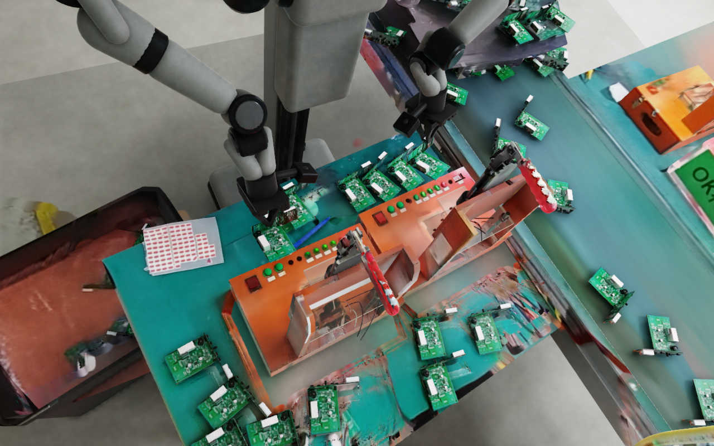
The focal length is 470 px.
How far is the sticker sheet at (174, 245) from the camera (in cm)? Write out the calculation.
Physical size ~ 15.1 cm
Opposite edges: (145, 251), (219, 238)
Size in pixels = sqrt((219 - 145)**2 + (251 - 238)**2) = 75 px
Distance from the camera = focal length * physical size / size in pixels = 470 * 15.1 / 75 = 94.6 cm
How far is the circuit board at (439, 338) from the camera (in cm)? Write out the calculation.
Physical size ~ 8.9 cm
Opposite edges: (434, 314), (443, 356)
Size in pixels = sqrt((443 - 434)**2 + (356 - 314)**2) = 43 px
Distance from the camera = focal length * physical size / size in pixels = 470 * 8.9 / 43 = 97.3 cm
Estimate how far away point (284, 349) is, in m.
0.88
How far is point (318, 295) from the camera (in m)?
0.72
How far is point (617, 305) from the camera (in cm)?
107.3
